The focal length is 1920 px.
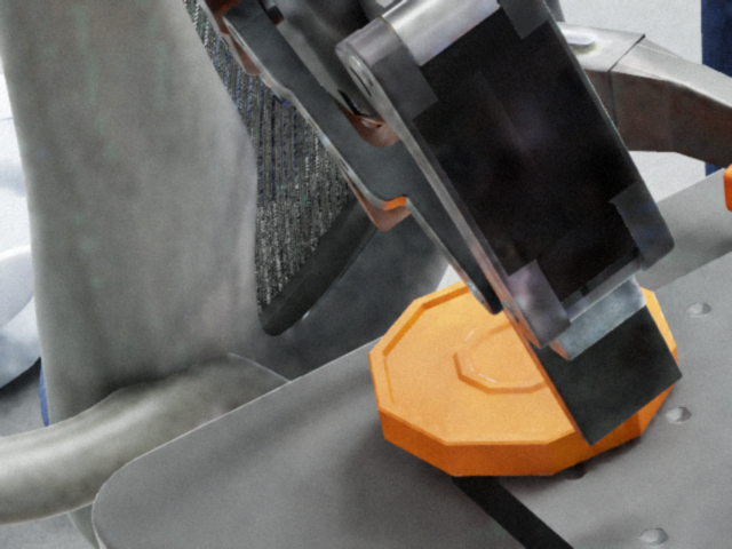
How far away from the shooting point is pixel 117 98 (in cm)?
49.3

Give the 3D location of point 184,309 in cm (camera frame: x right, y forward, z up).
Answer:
(-5.4, 57.5, -1.0)

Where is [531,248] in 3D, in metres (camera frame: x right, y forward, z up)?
(0.025, 0.287, 0.004)

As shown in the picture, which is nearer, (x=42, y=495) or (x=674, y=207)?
(x=674, y=207)

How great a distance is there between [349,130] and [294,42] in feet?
0.105

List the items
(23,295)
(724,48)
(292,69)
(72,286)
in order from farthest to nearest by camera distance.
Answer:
(23,295), (724,48), (72,286), (292,69)

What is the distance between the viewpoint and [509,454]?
369 millimetres

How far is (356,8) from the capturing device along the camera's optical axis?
294mm

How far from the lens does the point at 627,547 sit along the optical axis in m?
0.350

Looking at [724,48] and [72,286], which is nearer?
[72,286]

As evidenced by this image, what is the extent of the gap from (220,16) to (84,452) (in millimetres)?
246

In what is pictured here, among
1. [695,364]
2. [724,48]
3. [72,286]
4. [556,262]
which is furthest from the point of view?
[724,48]

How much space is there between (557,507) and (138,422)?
0.233 m

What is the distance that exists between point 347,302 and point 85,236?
21.3 cm

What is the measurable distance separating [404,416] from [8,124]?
0.663 metres

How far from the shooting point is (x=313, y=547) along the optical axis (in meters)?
0.386

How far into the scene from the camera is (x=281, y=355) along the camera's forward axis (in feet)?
2.256

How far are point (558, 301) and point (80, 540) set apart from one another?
24.10 inches

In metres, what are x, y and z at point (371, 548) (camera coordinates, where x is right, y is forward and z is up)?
(0.001, 0.383, -0.055)

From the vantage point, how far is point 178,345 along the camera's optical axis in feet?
1.921

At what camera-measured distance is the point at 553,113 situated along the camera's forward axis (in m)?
0.280

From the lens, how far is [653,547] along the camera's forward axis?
35.0cm
